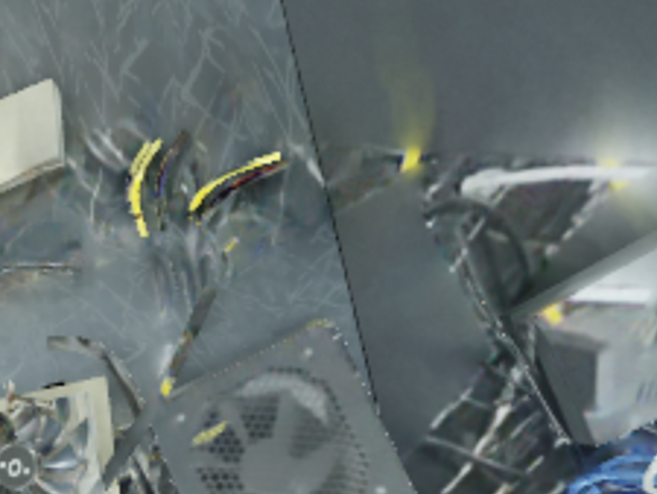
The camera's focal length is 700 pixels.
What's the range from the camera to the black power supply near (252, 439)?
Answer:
20.8 inches
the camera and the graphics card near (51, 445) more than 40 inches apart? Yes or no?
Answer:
no
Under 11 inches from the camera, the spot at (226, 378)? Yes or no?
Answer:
no
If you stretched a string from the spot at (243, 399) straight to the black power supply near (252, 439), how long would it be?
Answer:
1.2 inches
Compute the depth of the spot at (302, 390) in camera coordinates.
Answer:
21.3 inches
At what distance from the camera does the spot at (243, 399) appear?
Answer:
20.9 inches
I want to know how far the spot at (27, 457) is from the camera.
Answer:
18.9 inches
